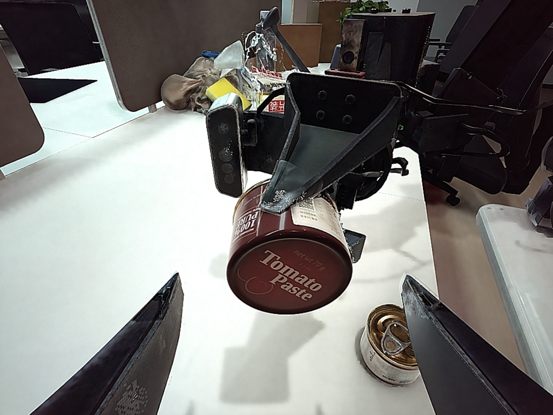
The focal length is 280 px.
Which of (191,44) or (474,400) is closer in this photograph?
(474,400)

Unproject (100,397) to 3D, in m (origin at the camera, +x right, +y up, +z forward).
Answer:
(-0.042, -0.046, 0.066)

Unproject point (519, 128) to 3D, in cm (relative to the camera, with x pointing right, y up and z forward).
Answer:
(109.3, 35.6, 124.5)

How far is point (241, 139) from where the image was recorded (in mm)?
202

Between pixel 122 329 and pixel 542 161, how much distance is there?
0.52 metres

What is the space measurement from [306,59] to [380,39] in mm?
1243

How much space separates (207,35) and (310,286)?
3.424 feet

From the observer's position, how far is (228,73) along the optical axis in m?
0.80

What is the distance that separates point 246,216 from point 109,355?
0.208 feet

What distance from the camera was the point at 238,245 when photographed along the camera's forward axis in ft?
0.35

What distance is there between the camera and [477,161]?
1.46 metres

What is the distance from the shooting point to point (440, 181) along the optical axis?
1.71 metres

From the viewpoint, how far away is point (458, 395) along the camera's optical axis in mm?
80

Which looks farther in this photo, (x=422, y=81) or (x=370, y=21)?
(x=422, y=81)

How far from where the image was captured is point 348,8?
1.19 m

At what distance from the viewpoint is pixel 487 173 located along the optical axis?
1380mm

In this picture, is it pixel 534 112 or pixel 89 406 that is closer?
pixel 89 406
